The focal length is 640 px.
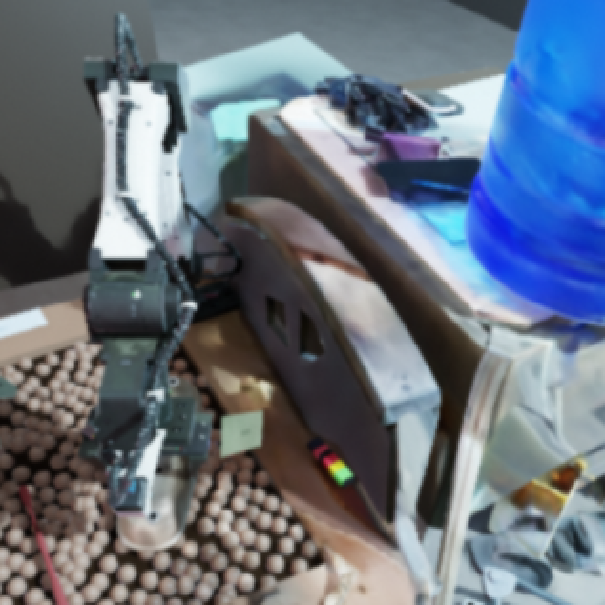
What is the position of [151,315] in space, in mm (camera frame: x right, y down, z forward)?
(-138, 14, 589)

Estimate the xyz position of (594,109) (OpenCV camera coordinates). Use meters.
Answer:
(0.242, -0.158, 0.534)

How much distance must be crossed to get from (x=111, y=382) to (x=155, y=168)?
216mm

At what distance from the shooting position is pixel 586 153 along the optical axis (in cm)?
55.0

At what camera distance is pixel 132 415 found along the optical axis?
564 mm

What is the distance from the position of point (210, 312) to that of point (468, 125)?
50.7cm

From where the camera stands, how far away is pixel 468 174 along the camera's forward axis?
84.9 cm

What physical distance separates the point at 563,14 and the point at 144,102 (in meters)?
0.383

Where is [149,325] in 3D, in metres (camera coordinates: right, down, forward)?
(-0.142, 0.023, 0.596)

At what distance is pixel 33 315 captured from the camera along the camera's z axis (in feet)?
3.281

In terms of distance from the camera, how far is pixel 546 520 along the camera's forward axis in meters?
1.099

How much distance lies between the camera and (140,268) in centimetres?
61.9

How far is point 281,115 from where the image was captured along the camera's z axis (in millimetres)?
1015

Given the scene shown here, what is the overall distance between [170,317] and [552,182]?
0.374 m

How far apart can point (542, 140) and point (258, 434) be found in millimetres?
499

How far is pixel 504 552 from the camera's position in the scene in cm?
115.2

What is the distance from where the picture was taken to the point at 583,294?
2.014 feet
